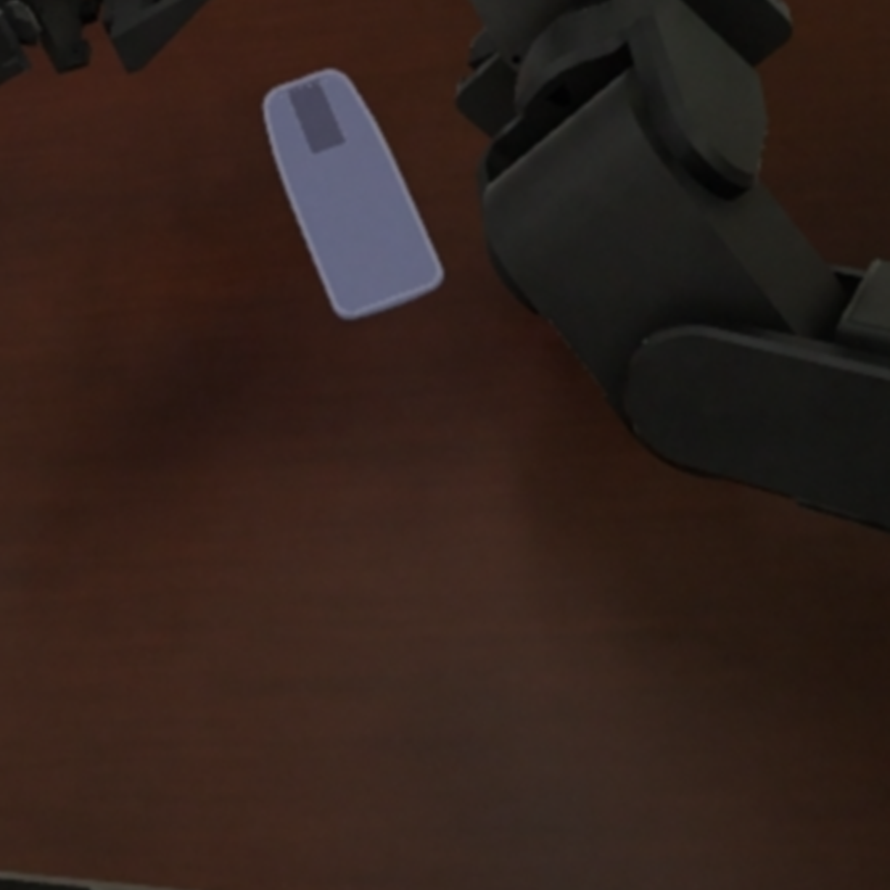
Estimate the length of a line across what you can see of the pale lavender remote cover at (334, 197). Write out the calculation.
Physical span: about 5.5 cm
Opposite edges: (295, 213), (398, 171)
Span in the image = sqrt((398 - 295)^2 + (213 - 171)^2) = 111 px
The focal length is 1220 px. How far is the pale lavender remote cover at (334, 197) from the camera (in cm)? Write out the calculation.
Distance from the camera = focal length * physical span / span in the image = 1220 * 5.5 / 111 = 60.5 cm
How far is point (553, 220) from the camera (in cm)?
34.8
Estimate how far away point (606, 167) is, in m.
0.336
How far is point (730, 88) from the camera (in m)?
0.368
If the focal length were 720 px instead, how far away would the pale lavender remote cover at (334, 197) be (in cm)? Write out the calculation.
Distance from the camera = focal length * physical span / span in the image = 720 * 5.5 / 111 = 35.7 cm
